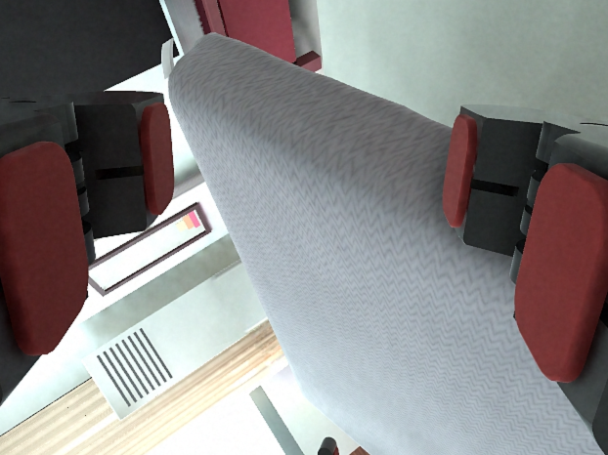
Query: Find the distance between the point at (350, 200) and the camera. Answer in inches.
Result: Somewhere near 7.8 in.
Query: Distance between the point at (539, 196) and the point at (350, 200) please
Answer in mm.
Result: 117 mm
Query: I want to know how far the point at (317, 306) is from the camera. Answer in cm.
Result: 33.4 cm.
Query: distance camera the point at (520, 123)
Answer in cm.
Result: It's roughly 11.6 cm from the lens.
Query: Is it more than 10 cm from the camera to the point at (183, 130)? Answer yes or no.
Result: Yes
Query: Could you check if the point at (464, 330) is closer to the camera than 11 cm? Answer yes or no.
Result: No
